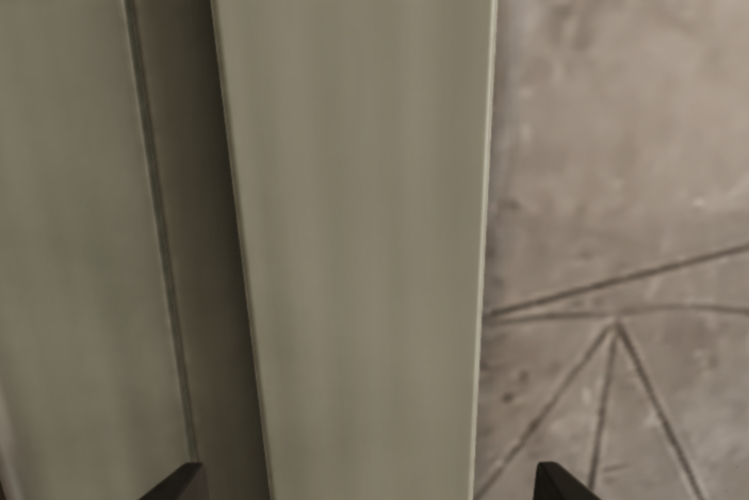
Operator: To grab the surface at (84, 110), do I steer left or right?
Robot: Looks like left.
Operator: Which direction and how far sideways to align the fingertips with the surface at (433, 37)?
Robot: 0.008 metres to the right or so.
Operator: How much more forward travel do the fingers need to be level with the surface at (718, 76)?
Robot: Something like 0.045 metres.
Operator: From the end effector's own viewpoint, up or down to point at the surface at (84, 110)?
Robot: Go up.
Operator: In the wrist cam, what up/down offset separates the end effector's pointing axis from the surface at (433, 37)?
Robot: You need 0.064 metres up.
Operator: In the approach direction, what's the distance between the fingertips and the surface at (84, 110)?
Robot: Approx. 0.027 metres.
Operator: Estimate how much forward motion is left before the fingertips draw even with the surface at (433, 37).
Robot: Approx. 0.021 metres.
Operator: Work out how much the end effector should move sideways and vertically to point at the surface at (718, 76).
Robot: 0.059 metres to the right and 0.055 metres up, roughly.
